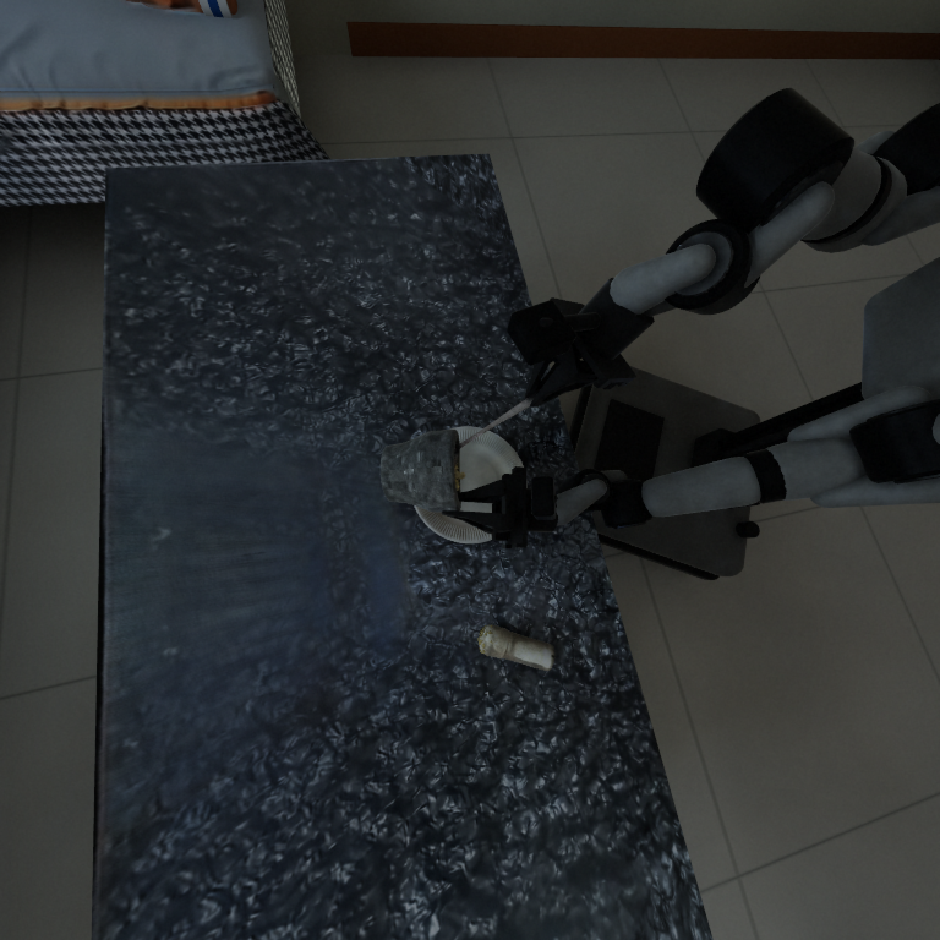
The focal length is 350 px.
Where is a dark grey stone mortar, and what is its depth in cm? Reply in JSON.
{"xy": [410, 474], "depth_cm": 41.7}
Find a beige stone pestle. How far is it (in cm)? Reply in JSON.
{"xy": [541, 656], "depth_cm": 47.3}
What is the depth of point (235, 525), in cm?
50.3
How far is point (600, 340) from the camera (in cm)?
32.1
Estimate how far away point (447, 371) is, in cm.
59.7
